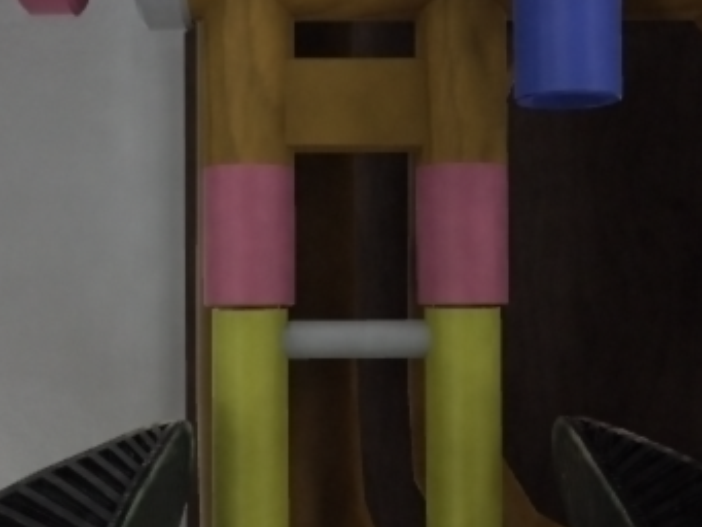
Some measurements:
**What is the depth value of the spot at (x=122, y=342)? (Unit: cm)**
around 29.9 centimetres

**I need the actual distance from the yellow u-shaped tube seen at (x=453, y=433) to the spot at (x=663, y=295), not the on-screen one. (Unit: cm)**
around 13.5 centimetres

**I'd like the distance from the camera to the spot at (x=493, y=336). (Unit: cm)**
around 17.3 centimetres

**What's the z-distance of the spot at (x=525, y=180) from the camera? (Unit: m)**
around 0.289 metres

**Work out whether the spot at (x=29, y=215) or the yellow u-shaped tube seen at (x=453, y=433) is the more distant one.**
the spot at (x=29, y=215)

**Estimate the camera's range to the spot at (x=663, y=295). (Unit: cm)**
around 28.8 centimetres

